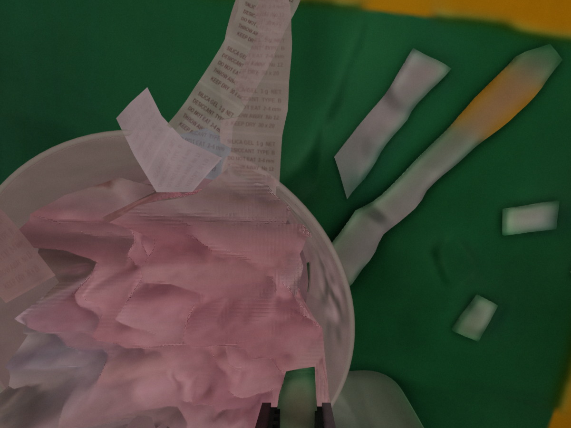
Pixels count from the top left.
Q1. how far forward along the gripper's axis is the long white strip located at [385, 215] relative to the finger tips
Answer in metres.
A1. 0.093 metres

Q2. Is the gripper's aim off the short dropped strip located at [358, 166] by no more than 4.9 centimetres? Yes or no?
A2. No

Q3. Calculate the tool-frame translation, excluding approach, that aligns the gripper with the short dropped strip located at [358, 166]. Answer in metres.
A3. Right: 0.041 metres, up: 0.114 metres

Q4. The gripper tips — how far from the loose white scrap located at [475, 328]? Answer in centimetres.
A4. 18.2 centimetres

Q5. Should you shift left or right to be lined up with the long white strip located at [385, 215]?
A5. Right

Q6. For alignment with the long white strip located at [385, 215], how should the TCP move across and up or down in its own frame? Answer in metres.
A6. Right: 0.059 metres, up: 0.080 metres

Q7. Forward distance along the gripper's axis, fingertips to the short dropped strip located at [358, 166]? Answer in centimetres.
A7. 9.2 centimetres

